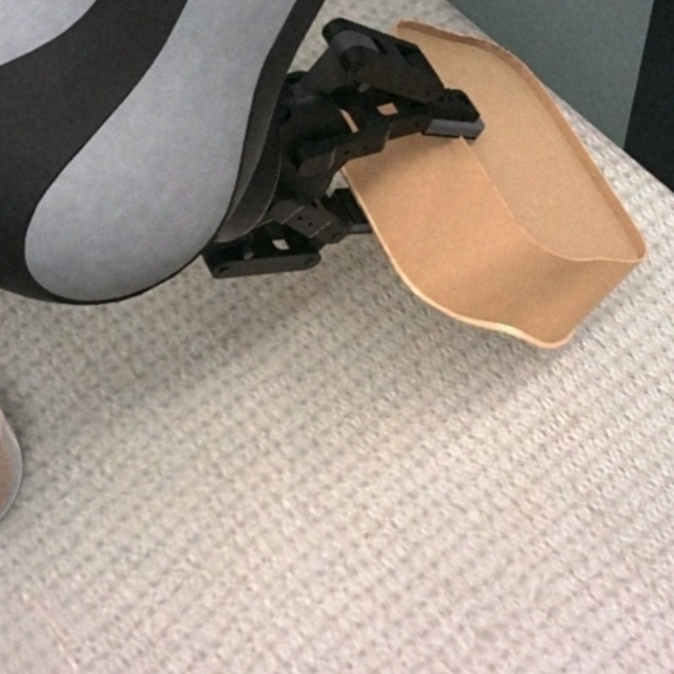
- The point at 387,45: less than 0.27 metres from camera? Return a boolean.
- False
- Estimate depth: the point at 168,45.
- The camera is 0.387 metres from the point at 168,45.
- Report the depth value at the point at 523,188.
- Somewhere near 0.695 metres.
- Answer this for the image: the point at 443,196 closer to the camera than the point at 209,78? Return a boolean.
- False
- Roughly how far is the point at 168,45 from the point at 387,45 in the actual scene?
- About 0.251 metres apart.
